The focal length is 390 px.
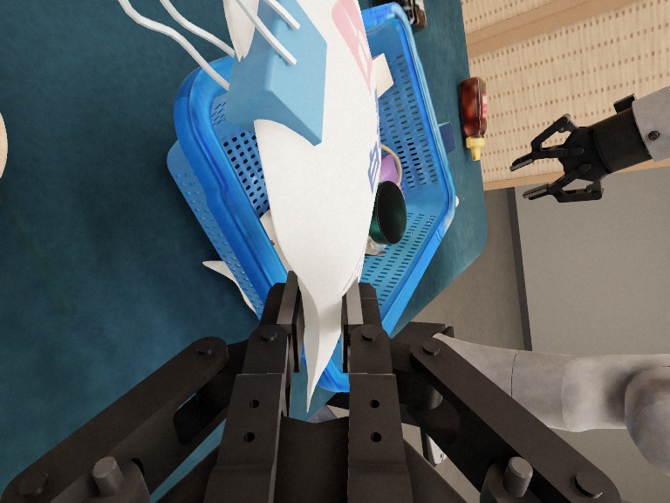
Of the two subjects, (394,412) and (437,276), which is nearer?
(394,412)

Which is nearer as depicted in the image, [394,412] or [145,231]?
[394,412]

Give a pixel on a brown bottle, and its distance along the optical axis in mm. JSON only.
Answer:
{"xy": [470, 95], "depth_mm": 861}

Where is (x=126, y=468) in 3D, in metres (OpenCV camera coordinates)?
(-0.050, 0.052, 0.094)

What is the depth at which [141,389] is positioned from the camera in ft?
0.346

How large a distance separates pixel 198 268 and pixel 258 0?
277 mm

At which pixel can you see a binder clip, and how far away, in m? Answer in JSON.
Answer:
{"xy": [297, 70], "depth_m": 0.084}

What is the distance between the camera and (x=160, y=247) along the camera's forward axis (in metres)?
0.312

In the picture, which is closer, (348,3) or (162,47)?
(348,3)

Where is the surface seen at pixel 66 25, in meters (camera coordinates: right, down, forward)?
(-0.181, -0.152, 0.266)

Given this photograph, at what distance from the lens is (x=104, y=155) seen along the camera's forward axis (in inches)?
11.07

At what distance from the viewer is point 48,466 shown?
8.7cm

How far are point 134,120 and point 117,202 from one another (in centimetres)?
6.5

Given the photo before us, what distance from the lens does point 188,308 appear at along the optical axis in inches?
12.93

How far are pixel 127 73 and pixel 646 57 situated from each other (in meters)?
1.311

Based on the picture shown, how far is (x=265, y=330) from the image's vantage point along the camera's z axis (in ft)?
0.407

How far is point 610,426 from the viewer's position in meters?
0.580

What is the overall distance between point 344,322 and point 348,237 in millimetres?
34

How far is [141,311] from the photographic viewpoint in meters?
0.297
